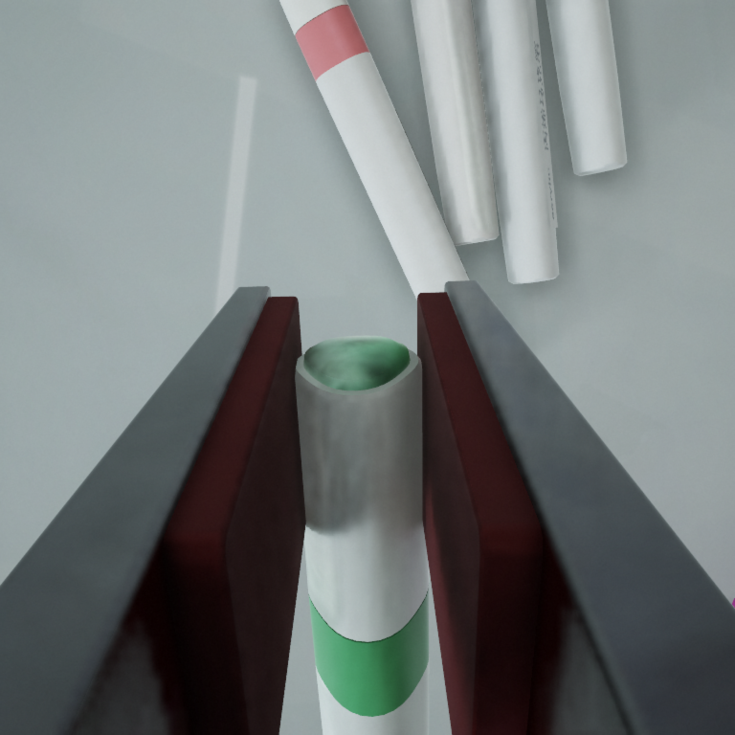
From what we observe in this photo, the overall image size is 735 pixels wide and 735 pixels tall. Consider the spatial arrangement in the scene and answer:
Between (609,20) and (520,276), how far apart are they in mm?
60

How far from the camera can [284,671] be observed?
5.2cm

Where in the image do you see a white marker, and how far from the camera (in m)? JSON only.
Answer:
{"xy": [355, 606], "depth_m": 0.069}

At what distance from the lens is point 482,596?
34 millimetres

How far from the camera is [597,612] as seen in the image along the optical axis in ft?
0.086

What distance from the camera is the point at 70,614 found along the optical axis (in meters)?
0.027

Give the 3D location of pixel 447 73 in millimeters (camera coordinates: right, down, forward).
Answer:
(18, -66, 152)

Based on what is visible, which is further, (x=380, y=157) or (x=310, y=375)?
(x=380, y=157)

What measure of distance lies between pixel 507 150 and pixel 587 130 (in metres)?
0.019

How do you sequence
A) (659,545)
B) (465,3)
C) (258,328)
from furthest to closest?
(465,3)
(258,328)
(659,545)

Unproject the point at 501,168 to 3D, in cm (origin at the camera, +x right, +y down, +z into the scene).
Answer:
(3.2, -4.7, 15.8)

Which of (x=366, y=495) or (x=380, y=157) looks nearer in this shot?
(x=366, y=495)

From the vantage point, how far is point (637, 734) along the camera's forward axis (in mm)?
22

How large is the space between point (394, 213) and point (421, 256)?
0.012m

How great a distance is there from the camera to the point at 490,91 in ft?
0.513

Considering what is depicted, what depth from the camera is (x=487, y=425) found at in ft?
0.139

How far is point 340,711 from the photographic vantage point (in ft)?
0.254
